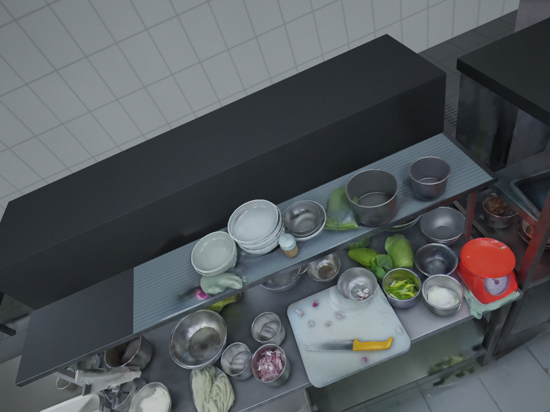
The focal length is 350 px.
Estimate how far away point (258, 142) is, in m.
2.392
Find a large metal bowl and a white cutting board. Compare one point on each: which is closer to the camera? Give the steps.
Large metal bowl: pixel (201, 326), depth ≈ 155.2 cm
White cutting board: pixel (373, 315), depth ≈ 137.0 cm
Comparison: 137.0 < 155.2
Answer: white cutting board
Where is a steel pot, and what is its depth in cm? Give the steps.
Position in the image: (430, 179)
Opposite edges: (429, 156), (429, 199)
Size in pixels = 199 - 156 = 43 px
Actual size ≈ 14.2 cm
Depth = focal length * actual size / size in pixels = 350 * 14.2 / 43 = 115.6 cm
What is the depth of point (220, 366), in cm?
145.6
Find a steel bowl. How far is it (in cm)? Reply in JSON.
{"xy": [302, 217], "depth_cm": 127.0}
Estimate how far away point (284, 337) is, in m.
1.452
